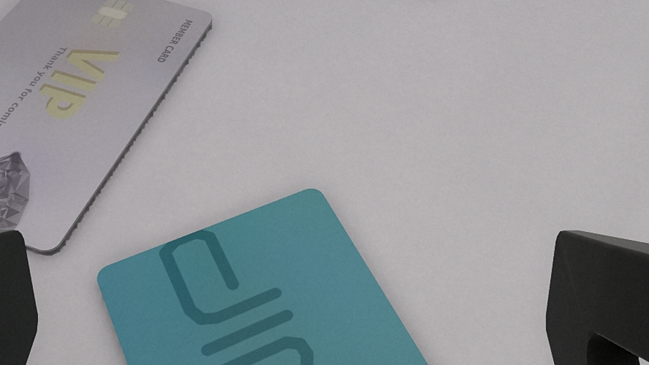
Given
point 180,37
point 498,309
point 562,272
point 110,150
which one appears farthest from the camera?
point 180,37

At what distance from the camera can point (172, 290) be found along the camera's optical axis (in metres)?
0.159

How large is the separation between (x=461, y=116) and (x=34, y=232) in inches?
4.30

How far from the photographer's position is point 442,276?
0.545 ft

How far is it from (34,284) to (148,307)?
0.088 ft

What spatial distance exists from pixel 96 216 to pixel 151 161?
0.020 meters

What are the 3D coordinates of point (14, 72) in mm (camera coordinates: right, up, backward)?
(-82, 29, -197)

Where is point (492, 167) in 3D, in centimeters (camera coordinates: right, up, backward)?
(4.2, 0.4, -18.5)

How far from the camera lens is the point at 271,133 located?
7.48 inches

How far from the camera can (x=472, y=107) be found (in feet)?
0.648

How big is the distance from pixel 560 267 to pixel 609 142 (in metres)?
0.114

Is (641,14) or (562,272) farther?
(641,14)

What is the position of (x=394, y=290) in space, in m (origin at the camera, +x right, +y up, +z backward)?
(0.016, -0.024, -0.163)

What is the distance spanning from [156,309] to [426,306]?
0.058m

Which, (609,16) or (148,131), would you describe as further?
(609,16)

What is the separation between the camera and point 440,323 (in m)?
0.159

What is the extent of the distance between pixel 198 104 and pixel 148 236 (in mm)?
42

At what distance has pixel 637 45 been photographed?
0.704 feet

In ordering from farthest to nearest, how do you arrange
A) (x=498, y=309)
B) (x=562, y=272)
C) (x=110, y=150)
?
(x=110, y=150) > (x=498, y=309) > (x=562, y=272)

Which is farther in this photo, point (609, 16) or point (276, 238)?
point (609, 16)

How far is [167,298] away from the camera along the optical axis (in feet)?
0.518

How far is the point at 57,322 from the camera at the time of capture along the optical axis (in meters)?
0.156

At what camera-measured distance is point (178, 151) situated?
0.185 meters
